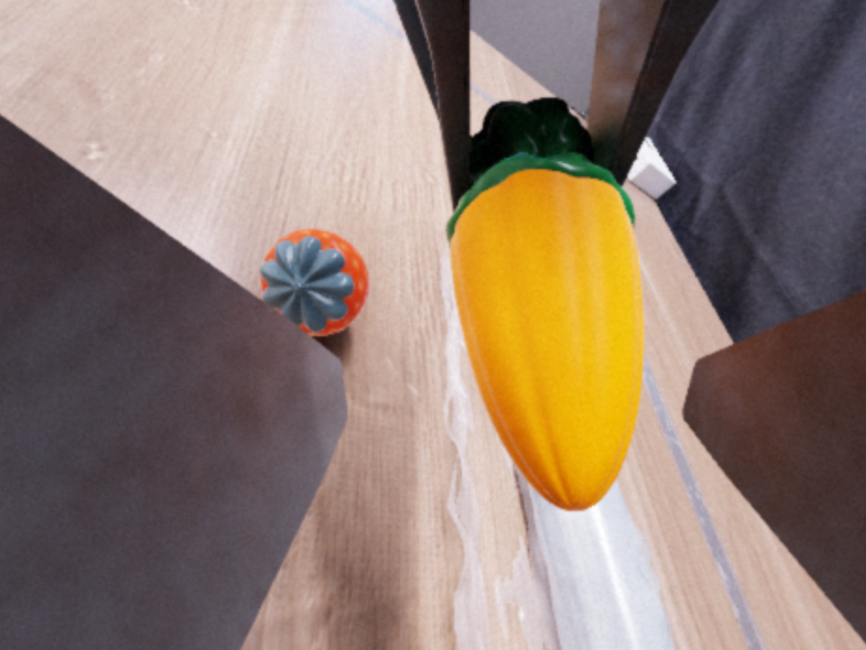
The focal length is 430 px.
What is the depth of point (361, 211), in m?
0.273
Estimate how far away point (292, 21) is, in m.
0.352
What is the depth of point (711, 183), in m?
0.685
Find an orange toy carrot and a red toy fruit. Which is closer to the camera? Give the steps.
Orange toy carrot: at (555, 410), depth ~ 6.2 cm
Red toy fruit: at (325, 263), depth ~ 17.4 cm
Compare the depths: 6.2 < 17.4
Answer: orange toy carrot
